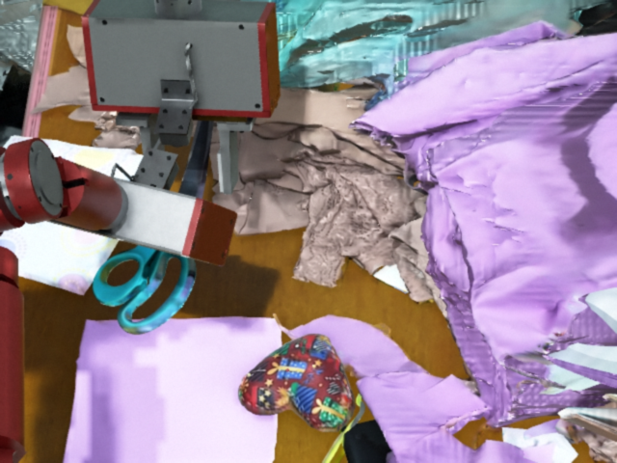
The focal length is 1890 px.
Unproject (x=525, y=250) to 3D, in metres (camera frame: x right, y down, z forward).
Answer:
(0.165, 0.014, 1.436)

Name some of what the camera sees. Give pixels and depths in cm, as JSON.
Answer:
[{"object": "colourful red pincushion", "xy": [281, 389], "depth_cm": 156.5}, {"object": "teal handled scissors", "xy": [152, 269], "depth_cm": 153.5}, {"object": "thin green strap", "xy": [328, 456], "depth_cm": 153.7}]

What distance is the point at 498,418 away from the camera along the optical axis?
153.3 centimetres

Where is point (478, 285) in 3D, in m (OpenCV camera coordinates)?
(0.129, 0.041, 1.435)

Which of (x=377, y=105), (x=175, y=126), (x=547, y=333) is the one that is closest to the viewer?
(x=547, y=333)

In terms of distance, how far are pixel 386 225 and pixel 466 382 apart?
6.61 inches

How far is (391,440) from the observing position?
59.21 inches

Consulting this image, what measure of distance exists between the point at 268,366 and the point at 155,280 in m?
0.125

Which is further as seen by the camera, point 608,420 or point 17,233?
point 17,233

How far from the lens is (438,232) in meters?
1.522

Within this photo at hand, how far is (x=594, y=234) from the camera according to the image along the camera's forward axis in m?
1.437

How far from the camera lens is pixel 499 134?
1.482 meters

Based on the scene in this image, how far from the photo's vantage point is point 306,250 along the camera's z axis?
1.671 meters

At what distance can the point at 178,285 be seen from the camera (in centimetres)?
152.4

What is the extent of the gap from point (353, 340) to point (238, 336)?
0.100 m

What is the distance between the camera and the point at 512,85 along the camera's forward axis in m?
1.596

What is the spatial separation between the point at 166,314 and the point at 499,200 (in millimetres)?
284

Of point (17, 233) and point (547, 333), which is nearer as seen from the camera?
point (547, 333)
